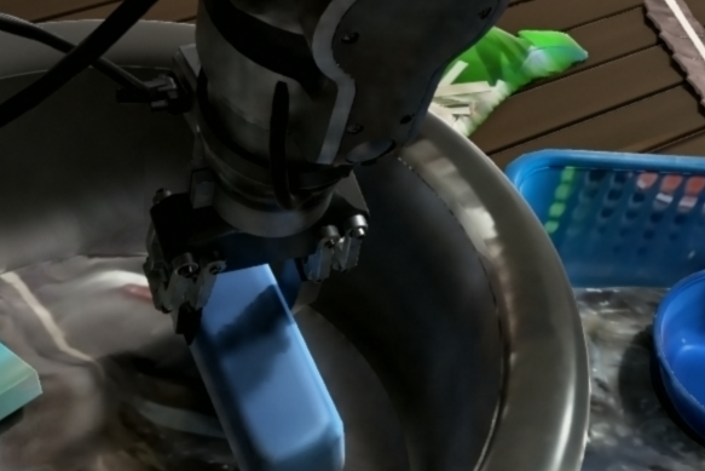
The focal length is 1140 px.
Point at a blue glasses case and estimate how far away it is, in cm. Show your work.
Pixel: (246, 308)
Endpoints: (214, 405), (314, 363)
Span in pixels = √((314 − 214)² + (405 − 363)²) = 108 px
True span ≈ 5.4 cm
Distance = focal length × true span ÷ span in pixels = 1140 × 5.4 ÷ 108 = 57.0 cm
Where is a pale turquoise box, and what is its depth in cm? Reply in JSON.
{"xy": [7, 379], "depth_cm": 57.2}
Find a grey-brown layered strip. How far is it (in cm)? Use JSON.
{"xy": [689, 44], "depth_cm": 115.6}
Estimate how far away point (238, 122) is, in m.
0.40
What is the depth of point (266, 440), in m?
0.51
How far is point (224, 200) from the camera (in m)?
0.45
